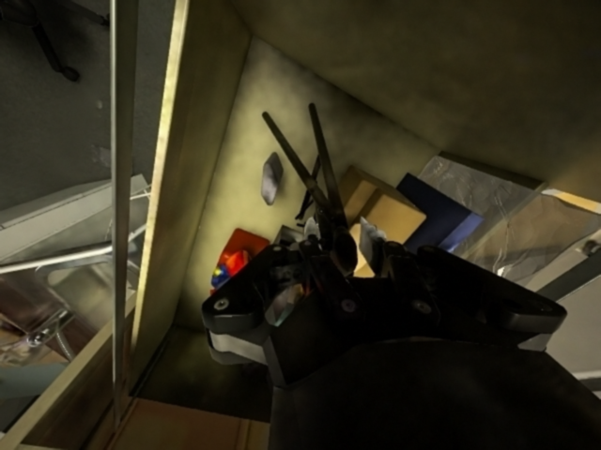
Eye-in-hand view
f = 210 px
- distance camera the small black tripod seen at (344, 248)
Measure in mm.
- The depth is 127 millimeters.
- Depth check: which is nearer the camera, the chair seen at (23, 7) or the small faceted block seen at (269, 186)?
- The small faceted block is nearer.
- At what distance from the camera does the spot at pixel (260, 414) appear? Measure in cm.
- I'd estimate 47.7 centimeters.
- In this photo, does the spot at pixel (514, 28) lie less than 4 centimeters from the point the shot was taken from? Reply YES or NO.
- NO
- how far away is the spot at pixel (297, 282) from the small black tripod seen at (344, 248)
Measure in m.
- About 0.035 meters.
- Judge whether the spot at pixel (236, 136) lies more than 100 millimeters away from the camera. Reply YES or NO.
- YES
